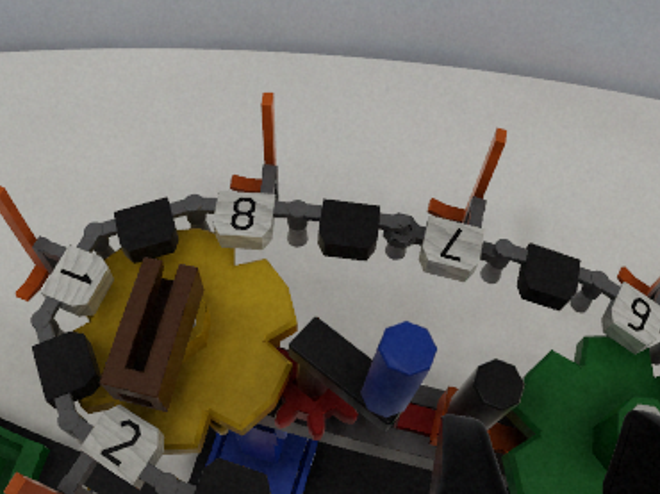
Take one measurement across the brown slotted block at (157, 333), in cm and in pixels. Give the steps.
True size ~ 2.3 cm
Endpoints: (119, 322), (187, 342)
Size in pixels = sqrt((187 - 119)**2 + (342 - 322)**2) = 71 px
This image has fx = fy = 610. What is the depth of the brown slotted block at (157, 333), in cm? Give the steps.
Depth = focal length * true size / size in pixels = 610 * 2.3 / 71 = 19.8 cm
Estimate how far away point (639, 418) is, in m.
0.102
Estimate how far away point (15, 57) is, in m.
0.512
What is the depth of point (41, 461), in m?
0.321
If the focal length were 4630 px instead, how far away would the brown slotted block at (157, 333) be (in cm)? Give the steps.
Depth = focal length * true size / size in pixels = 4630 * 2.3 / 71 = 150.0 cm
